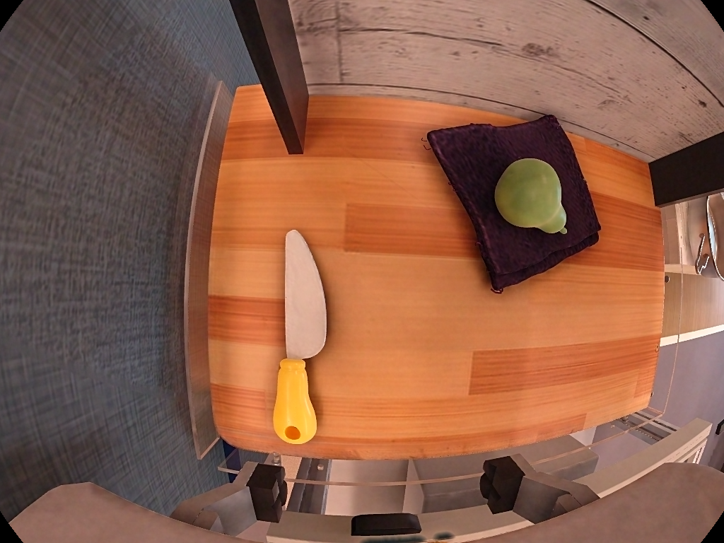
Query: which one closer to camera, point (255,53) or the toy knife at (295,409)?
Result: point (255,53)
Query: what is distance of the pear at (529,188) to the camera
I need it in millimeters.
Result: 129 millimeters
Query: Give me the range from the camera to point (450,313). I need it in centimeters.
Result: 18 centimeters
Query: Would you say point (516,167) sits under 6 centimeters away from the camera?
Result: nope
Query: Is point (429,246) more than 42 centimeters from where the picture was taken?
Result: nope
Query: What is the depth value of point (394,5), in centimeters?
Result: 10 centimeters
